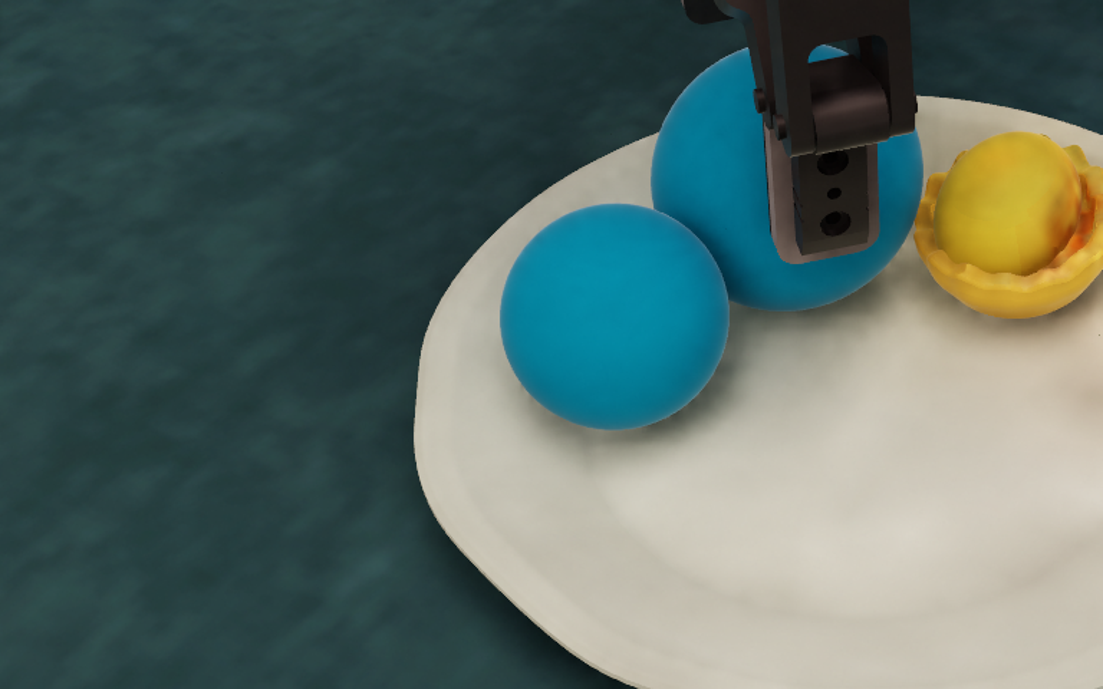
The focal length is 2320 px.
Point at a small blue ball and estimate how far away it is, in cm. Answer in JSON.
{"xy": [634, 283], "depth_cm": 48.8}
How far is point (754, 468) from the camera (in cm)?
50.8
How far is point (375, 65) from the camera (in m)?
0.644
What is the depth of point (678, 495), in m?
0.505
